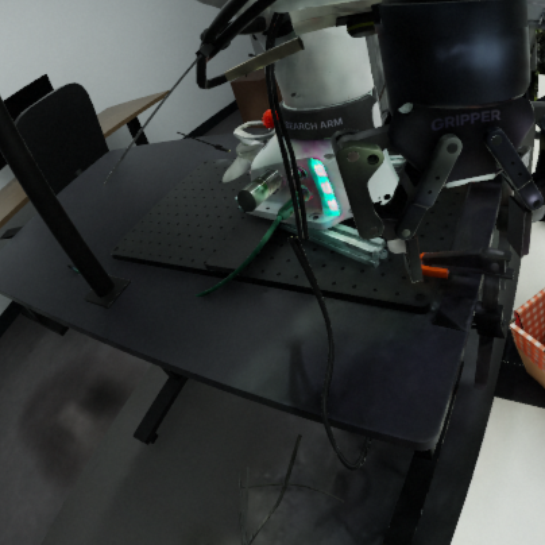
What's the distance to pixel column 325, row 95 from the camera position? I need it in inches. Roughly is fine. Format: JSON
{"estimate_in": 16}

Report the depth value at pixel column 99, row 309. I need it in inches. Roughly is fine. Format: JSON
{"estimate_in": 24}

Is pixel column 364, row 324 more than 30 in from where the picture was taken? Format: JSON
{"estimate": false}

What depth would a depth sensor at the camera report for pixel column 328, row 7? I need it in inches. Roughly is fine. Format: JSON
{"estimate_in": 8}

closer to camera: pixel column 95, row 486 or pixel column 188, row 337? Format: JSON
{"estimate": "pixel column 188, row 337"}

